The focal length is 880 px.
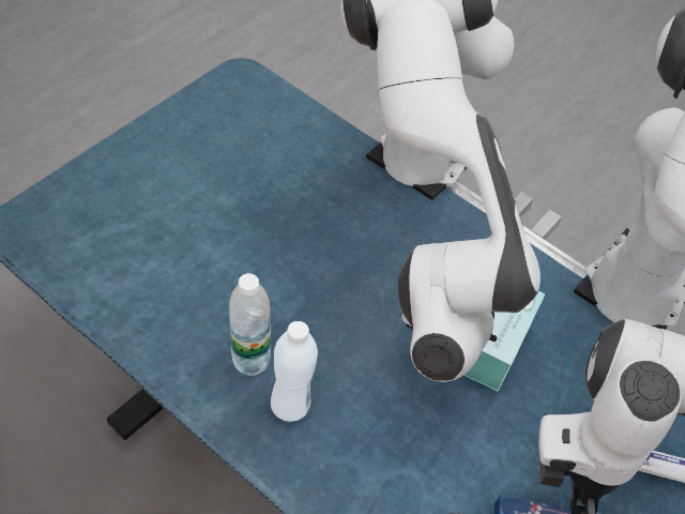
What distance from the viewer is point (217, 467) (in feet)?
7.094

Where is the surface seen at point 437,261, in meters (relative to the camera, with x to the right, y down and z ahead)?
(0.123, 0.006, 1.145)

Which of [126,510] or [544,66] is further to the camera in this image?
[544,66]

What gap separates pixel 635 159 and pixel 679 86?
1965 millimetres

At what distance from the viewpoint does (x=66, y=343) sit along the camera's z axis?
2.344m

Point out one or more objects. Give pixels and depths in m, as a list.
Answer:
- clear water bottle [257,319]: 1.346 m
- white bottle [295,371]: 1.299 m

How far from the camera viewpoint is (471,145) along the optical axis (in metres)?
1.116

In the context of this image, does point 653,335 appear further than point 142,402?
No

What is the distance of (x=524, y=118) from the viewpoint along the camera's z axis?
3.018 meters

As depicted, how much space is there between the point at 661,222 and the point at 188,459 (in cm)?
129.0

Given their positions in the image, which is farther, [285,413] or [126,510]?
[126,510]

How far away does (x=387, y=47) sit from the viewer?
1.127m

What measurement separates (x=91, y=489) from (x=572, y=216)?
1.625 meters

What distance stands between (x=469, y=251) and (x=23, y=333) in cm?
160.0

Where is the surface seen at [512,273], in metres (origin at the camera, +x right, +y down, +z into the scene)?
(0.213, 0.021, 1.103)

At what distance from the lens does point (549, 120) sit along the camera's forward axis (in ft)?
9.911

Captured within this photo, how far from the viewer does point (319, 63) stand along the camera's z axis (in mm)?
3112

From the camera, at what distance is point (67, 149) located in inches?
109.10
